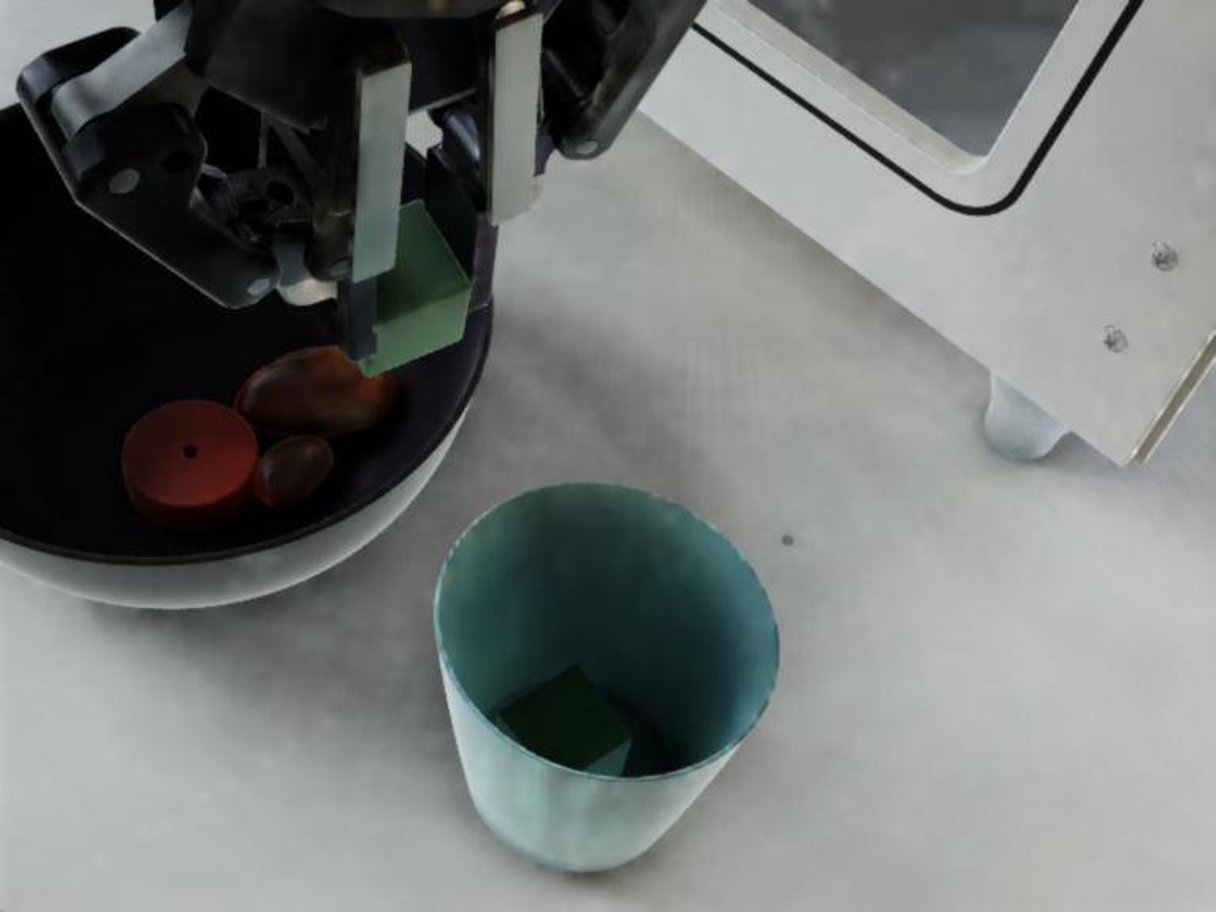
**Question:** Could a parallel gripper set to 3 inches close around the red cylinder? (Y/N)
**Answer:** Y.

